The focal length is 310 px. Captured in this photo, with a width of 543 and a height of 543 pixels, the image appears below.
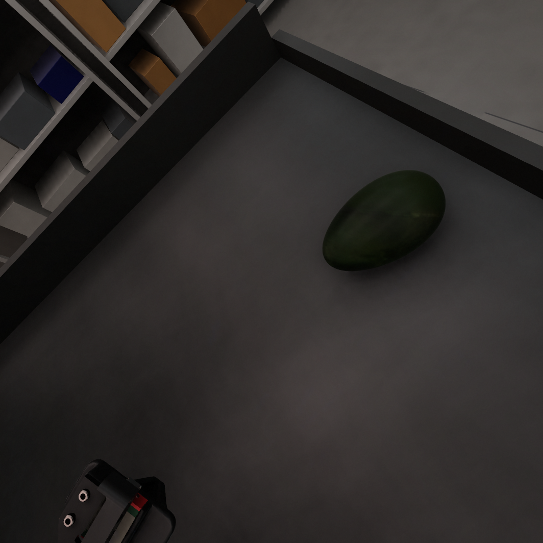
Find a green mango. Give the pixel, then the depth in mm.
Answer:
(353, 240), 237 mm

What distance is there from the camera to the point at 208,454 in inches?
11.44

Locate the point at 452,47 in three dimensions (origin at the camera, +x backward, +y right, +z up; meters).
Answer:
(-1.281, 0.735, 0.912)

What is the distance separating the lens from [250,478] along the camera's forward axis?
0.872 feet

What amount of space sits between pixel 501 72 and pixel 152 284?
1439 mm

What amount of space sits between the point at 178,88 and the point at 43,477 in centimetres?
51.7

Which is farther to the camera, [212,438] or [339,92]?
[339,92]

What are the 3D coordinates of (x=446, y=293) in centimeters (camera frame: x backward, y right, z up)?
(-24.6, 13.6, -1.7)

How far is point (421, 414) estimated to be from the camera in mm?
227

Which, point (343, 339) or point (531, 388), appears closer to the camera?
point (531, 388)

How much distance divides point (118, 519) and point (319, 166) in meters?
0.334

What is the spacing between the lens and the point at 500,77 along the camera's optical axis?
44.96 inches

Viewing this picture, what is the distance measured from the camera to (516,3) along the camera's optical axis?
1.217m

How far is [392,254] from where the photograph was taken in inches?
9.36

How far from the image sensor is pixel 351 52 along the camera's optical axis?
1.543m

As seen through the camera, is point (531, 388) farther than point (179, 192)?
No

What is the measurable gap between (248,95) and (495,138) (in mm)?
336

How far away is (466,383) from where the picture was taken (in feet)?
0.724
